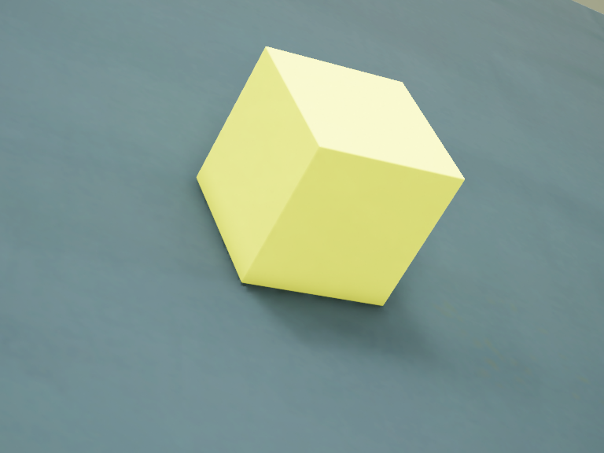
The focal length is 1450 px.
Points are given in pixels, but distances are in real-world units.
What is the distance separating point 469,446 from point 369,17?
214 mm

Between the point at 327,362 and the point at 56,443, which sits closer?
the point at 56,443

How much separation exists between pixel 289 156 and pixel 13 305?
0.072 metres

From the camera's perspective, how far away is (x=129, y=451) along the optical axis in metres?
0.270

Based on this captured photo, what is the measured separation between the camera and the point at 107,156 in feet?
1.145

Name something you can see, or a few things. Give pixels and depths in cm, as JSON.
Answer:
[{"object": "yellow block", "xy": [327, 171], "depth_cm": 31.8}]

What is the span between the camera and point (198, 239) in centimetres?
33.9

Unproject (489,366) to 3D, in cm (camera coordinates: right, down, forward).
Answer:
(4.6, 3.4, 35.4)

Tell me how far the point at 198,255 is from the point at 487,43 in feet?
0.761

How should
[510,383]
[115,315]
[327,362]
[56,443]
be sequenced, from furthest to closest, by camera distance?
1. [510,383]
2. [327,362]
3. [115,315]
4. [56,443]

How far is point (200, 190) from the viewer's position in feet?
1.169

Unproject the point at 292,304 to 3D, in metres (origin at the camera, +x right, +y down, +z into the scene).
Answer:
(-0.002, 0.018, 0.335)

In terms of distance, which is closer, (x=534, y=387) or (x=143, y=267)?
(x=143, y=267)

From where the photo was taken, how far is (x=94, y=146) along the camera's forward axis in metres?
0.350

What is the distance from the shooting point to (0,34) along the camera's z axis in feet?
1.219

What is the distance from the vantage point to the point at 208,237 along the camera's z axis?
0.341 m

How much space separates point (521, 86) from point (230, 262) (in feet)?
0.686

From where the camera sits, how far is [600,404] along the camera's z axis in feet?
1.196
